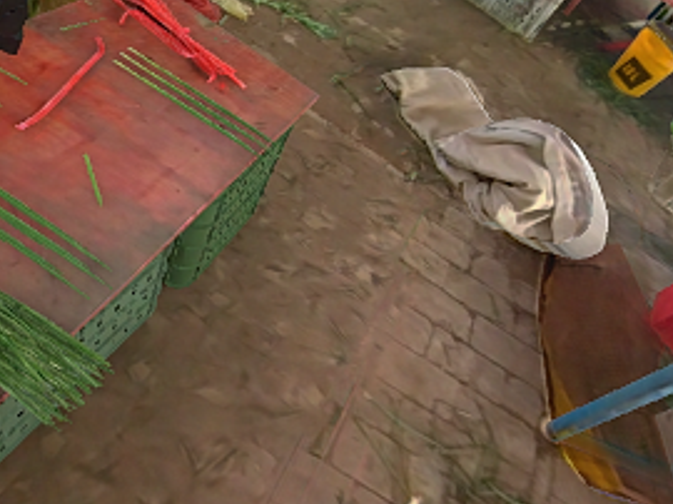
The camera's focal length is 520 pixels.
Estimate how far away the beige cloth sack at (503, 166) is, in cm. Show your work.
Actual span ≈ 85.7 cm
Edge pixels: (396, 108), (607, 223)
Span in the image = sqrt((607 - 396)^2 + (223 - 108)^2) = 240 px
Distance from the camera = focal length * actual span / span in the image = 520 * 85.7 / 240 = 185.7 cm
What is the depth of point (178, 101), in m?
1.029
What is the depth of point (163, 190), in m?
0.894
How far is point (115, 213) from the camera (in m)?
0.834
